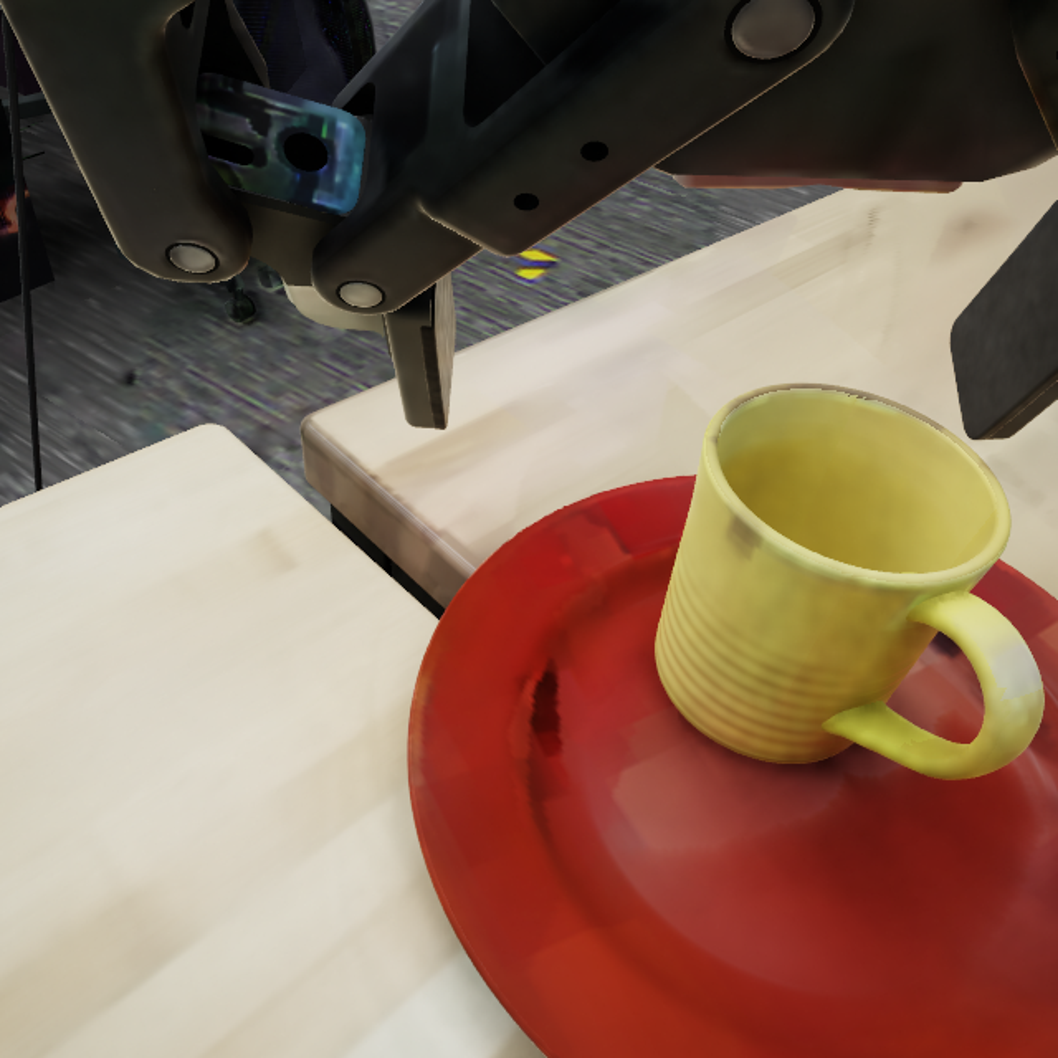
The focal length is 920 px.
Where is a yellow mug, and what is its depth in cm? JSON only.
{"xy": [824, 625], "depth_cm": 25.7}
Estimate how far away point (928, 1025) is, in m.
0.253
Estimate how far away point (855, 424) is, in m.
0.308
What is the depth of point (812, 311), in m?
0.554
